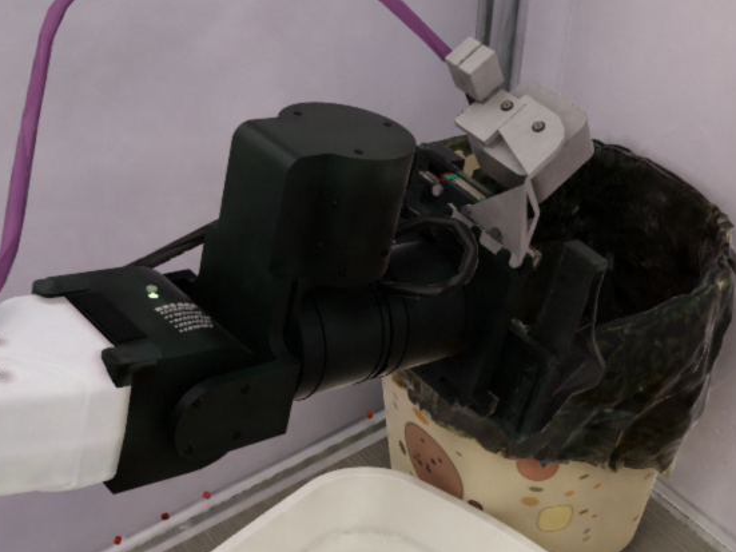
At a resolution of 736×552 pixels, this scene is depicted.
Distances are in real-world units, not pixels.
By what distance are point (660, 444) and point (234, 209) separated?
418mm

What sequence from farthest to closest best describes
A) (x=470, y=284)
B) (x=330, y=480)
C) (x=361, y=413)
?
1. (x=361, y=413)
2. (x=330, y=480)
3. (x=470, y=284)

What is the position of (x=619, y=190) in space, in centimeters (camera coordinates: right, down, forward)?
(18.9, -6.4, 90.5)

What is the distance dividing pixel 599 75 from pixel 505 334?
0.396 meters

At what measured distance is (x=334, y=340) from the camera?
0.502 metres

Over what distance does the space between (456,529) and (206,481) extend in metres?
0.264

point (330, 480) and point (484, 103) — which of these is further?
point (330, 480)

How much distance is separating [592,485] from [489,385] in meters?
0.261

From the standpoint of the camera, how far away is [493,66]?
1.715 ft

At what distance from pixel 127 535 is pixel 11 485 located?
0.565 meters

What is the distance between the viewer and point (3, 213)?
2.516ft

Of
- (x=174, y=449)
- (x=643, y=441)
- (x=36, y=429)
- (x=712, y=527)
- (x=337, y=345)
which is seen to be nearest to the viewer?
(x=36, y=429)

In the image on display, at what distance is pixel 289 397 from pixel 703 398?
1.343 ft

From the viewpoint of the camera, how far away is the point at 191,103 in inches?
32.10

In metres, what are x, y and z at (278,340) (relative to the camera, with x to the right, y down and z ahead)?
(-0.035, 0.025, 0.478)

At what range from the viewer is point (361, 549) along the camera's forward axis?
883mm

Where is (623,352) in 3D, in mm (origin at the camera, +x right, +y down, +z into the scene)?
(154, 46, 728)

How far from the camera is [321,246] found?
1.523ft

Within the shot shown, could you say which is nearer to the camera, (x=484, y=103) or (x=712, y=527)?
(x=484, y=103)

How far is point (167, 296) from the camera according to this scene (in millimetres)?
476

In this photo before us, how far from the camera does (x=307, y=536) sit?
861mm

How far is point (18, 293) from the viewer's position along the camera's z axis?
0.804m

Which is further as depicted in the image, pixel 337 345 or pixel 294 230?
pixel 337 345
